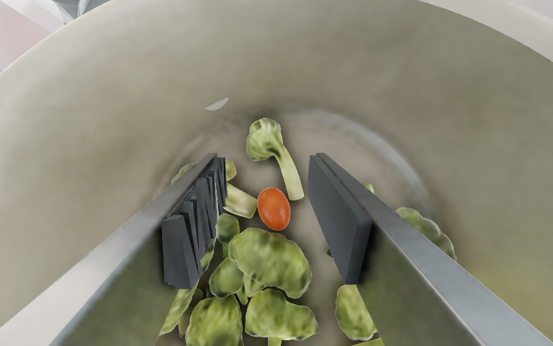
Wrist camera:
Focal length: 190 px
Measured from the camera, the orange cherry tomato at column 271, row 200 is 13.0 cm away.
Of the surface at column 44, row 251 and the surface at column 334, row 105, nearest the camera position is the surface at column 44, row 251.
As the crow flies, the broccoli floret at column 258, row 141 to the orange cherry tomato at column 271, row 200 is 4.2 cm.
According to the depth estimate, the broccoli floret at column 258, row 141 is 13.4 cm from the camera.
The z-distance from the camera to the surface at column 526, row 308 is 8.9 cm.
